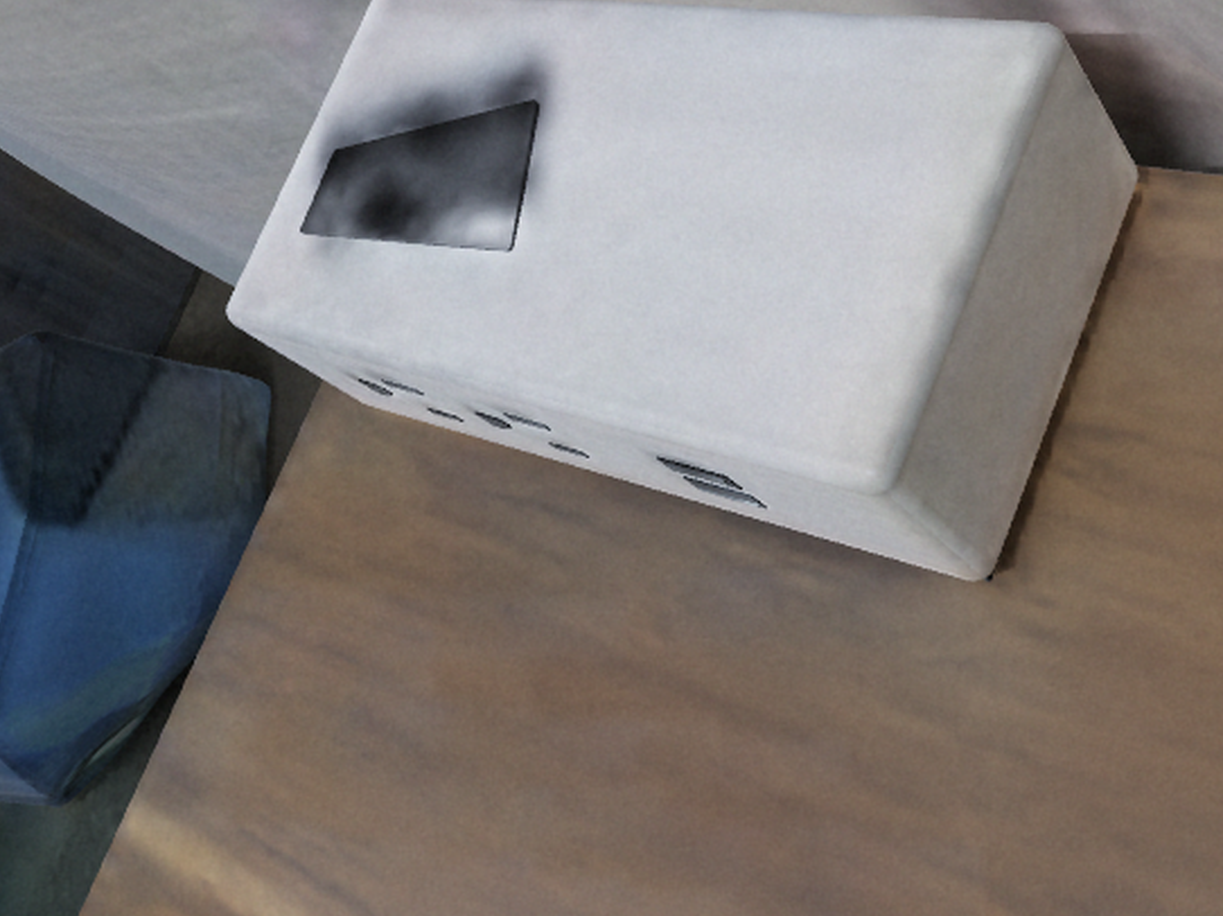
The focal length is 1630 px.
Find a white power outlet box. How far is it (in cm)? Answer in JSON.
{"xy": [892, 260], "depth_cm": 22.2}
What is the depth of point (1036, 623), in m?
0.24
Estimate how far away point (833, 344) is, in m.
0.22
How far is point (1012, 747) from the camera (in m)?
0.24
